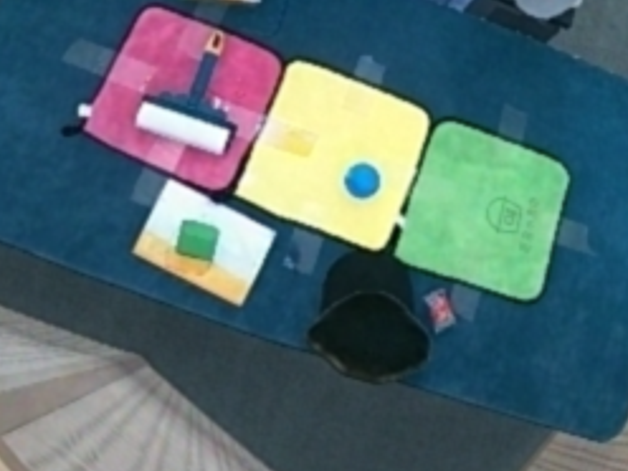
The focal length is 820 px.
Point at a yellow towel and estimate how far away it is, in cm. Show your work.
Location: (287, 160)
Edge pixels: (304, 225), (351, 76)
Size in the image = √((351 − 304)² + (225 − 76)²) = 156 px
True size ≈ 28.9 cm
Depth = focal length × true size / size in the image = 820 × 28.9 / 156 = 151.9 cm
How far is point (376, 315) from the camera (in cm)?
132.7
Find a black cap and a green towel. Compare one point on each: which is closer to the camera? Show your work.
Black cap: at (355, 315), depth ≈ 132.5 cm
Green towel: at (520, 193), depth ≈ 149.9 cm
Compare the depths: 132.5 < 149.9
Closer: black cap
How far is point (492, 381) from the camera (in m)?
1.42
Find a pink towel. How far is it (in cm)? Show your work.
Location: (150, 62)
Edge pixels: (73, 40), (265, 117)
Size in the image = √((265 − 73)² + (117 − 40)²) = 207 px
True size ≈ 38.0 cm
Depth = focal length × true size / size in the image = 820 × 38.0 / 207 = 150.5 cm
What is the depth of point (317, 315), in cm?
140.8
